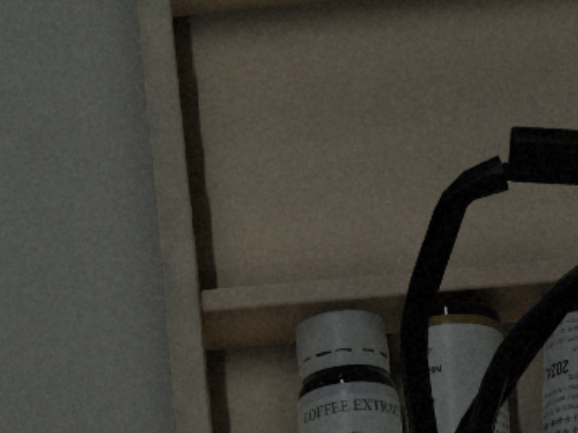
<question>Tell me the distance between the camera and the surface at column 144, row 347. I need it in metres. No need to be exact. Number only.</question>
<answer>1.3</answer>
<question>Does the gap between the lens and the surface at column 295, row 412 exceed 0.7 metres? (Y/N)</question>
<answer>Y</answer>
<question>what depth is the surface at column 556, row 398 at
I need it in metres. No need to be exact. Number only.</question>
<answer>1.3</answer>
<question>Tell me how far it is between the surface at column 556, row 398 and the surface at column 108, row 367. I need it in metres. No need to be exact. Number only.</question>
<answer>0.1</answer>
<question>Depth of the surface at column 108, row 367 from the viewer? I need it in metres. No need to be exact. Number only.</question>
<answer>1.3</answer>
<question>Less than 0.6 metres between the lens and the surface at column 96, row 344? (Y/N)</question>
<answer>N</answer>
